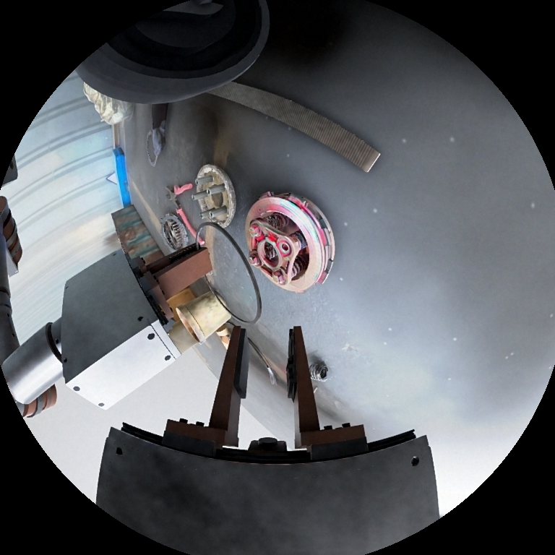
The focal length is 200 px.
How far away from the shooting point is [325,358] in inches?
12.01

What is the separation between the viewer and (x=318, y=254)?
6.89 inches

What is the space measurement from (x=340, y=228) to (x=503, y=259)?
157 millimetres

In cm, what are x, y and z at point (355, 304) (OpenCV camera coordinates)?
(8.9, 3.1, 21.4)

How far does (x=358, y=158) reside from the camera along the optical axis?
13.2 centimetres

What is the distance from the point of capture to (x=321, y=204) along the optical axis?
0.185 meters

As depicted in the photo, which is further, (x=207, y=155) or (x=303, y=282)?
(x=207, y=155)

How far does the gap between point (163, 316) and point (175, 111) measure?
399 mm

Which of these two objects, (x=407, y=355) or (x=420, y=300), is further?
(x=407, y=355)

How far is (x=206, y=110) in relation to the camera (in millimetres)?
215

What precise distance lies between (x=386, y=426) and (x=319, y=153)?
1.516 ft

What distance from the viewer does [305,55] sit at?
101 millimetres

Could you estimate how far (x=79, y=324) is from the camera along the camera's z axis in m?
0.093

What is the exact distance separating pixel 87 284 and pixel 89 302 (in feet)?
0.111

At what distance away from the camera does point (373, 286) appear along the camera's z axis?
0.617 ft

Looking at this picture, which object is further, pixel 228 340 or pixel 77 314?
pixel 228 340

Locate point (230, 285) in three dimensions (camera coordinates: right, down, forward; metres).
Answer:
(-0.098, 0.018, 0.415)
